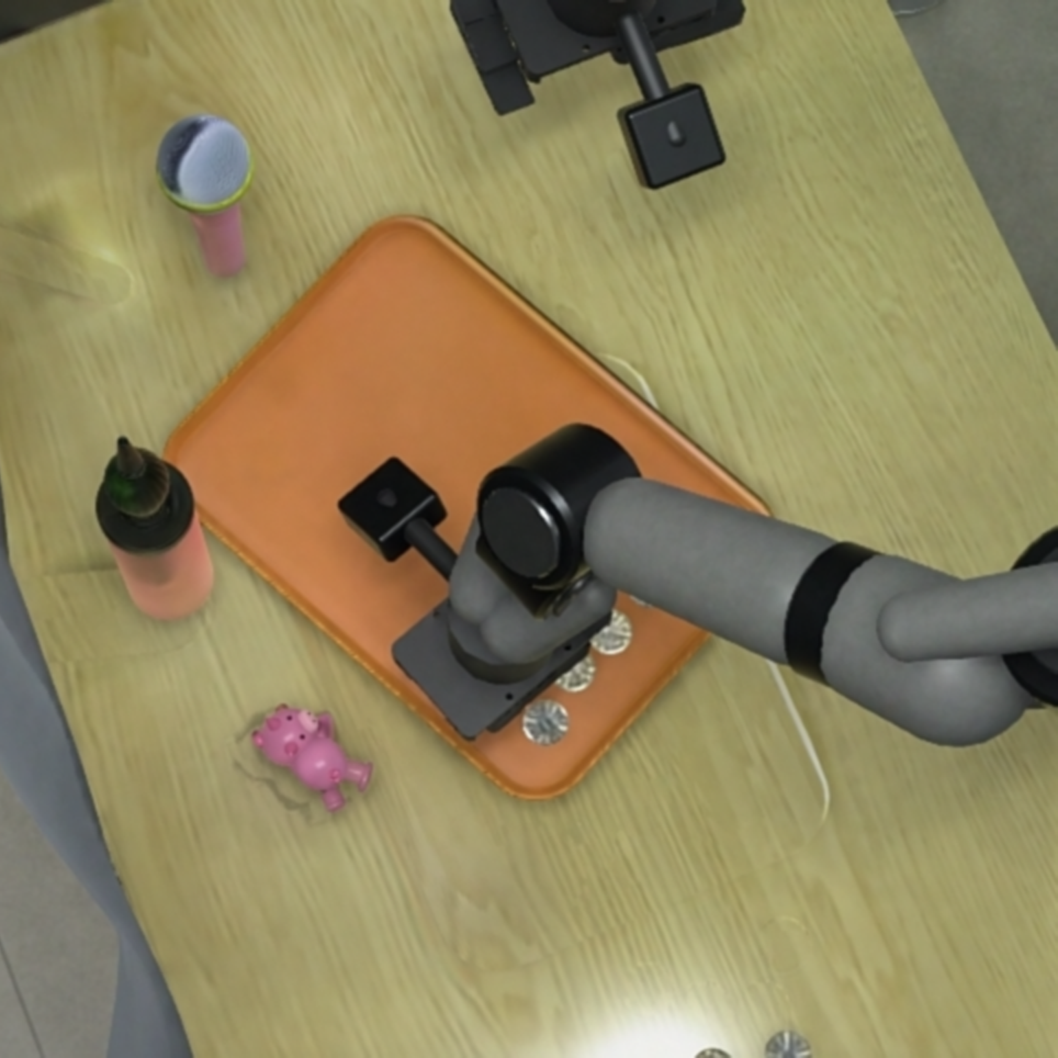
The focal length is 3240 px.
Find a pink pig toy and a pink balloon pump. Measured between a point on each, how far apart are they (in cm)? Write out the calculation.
Pink pig toy: pixel (300, 733), depth ≈ 175.9 cm
Pink balloon pump: pixel (168, 568), depth ≈ 169.2 cm
Gap across the image ≈ 11.3 cm
Depth gap = 175.9 - 169.2 = 6.7 cm
Straight-line distance = √(gap across the image² + depth gap²) = √(11.3² + 6.7²) = 13.1 cm
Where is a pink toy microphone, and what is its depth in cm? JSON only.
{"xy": [208, 158], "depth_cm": 168.2}
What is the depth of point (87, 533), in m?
1.818
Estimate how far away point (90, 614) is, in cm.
180.6
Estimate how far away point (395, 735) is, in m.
1.784
